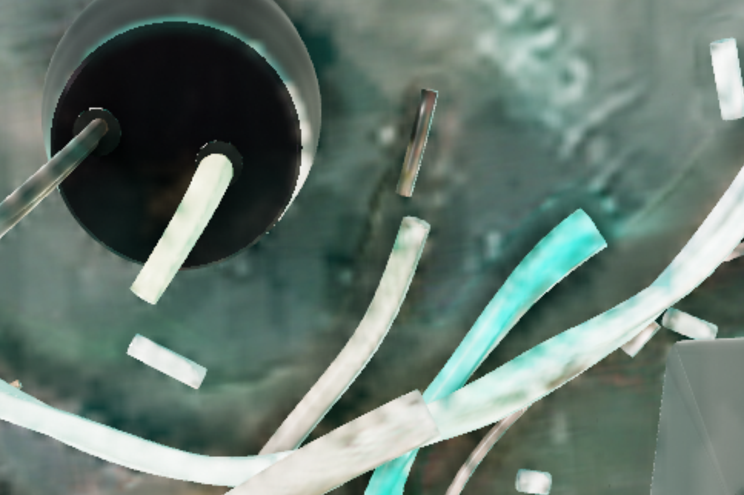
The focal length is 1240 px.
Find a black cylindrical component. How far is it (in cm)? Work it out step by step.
Location: (172, 60)
Opposite edges: (41, 108), (259, 241)
Span in pixels = √((259 − 41)² + (241 − 108)²) = 255 px
True span ≈ 3.3 cm
Distance = focal length × true span ÷ span in pixels = 1240 × 3.3 ÷ 255 = 16.0 cm
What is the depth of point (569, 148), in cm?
20.0
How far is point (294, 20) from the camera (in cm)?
19.4
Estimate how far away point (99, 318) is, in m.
0.209
